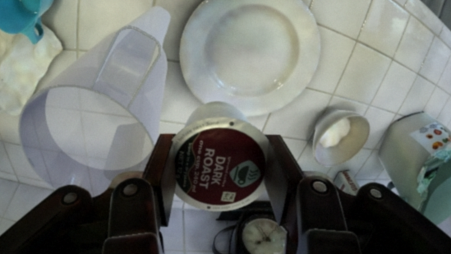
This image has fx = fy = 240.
<question>Is the small coffee pod small enough across to fit a 0.68 inches opening? Return a boolean.</question>
<answer>False</answer>
<question>What distance is there between the white plate located at <245, 45> and the teal blue cup located at <13, 5> (inches)? No need to be exact.</question>
<answer>14 inches.</answer>
<question>wondering how long the small coffee pod is
Measure in inches. No need to be exact.</question>
<answer>2 inches.</answer>
<question>Checking: how far is the small coffee pod located at <225, 149> from the white bowl located at <329, 140> (inches)? No need to be exact.</question>
<answer>16 inches.</answer>
<question>I'd like the distance from the camera to the small coffee pod. Measure in inches. No need to be exact.</question>
<answer>4 inches.</answer>
